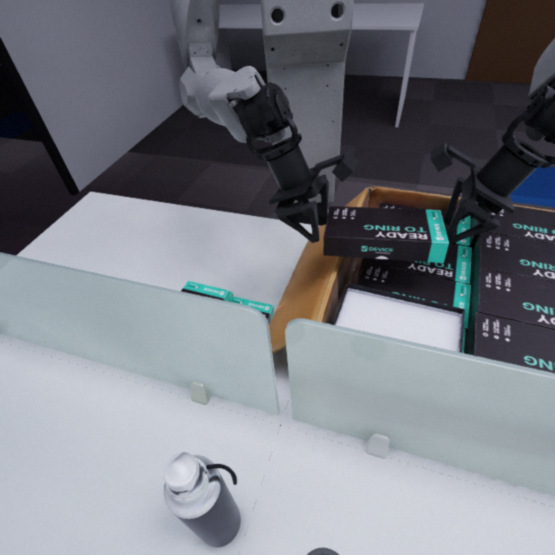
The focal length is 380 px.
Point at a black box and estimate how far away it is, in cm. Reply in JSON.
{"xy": [349, 234], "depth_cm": 62.8}
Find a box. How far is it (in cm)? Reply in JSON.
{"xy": [486, 245], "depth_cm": 70.3}
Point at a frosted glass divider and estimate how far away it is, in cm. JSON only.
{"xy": [519, 429], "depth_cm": 49.4}
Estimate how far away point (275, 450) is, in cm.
67.2
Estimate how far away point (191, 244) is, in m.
1.088
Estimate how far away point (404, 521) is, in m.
0.586
